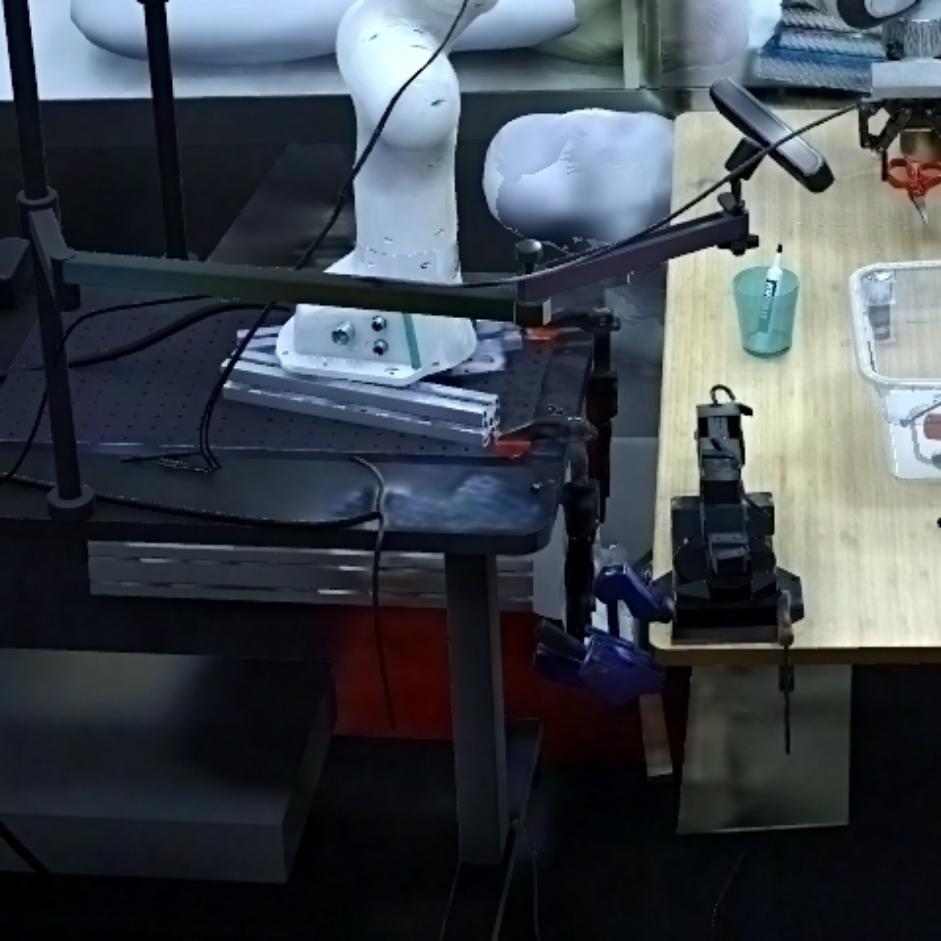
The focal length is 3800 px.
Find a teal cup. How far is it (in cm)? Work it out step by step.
Pixel: (767, 316)
Opposite edges: (737, 312), (795, 312)
Size in pixels = 795 − 737 = 58 px
Actual size ≈ 6.5 cm
Depth = focal length × actual size / size in pixels = 3800 × 6.5 / 58 = 425.9 cm
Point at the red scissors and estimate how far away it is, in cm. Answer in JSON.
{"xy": [922, 187], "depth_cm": 441.3}
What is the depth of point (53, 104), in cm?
489.1
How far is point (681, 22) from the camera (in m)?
4.87
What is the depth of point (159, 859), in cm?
456.4
